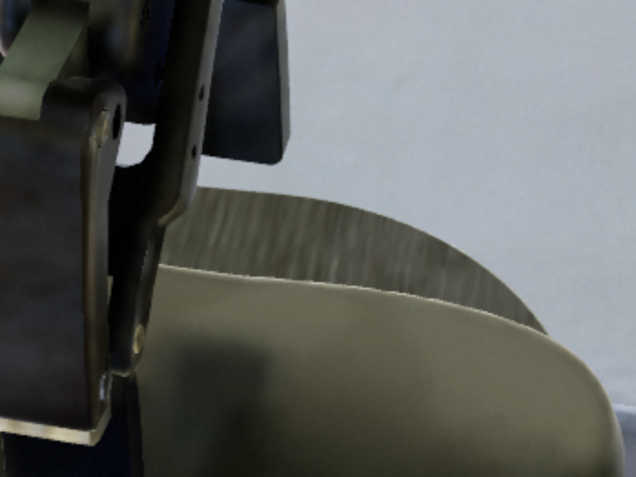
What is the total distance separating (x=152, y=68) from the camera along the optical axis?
864mm

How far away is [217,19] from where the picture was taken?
873 millimetres

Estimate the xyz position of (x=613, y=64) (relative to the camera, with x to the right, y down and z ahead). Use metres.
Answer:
(0.090, -0.053, 1.710)

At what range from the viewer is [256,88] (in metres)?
0.958

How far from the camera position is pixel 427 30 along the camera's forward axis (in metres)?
1.722

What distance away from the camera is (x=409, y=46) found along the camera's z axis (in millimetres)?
1717

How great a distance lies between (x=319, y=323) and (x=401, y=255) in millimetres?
260

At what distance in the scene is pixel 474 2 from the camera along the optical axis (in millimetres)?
1731

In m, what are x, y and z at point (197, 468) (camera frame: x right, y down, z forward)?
(-0.020, 0.039, 0.943)

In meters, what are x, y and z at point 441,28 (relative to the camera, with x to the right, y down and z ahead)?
(0.038, -0.065, 1.723)

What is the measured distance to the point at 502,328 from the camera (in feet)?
3.204

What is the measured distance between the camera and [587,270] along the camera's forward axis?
1.649 metres

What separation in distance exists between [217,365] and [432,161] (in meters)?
0.722

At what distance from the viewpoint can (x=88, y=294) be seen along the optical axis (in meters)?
0.837

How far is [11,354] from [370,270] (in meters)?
0.387

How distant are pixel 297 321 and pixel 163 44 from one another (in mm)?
115
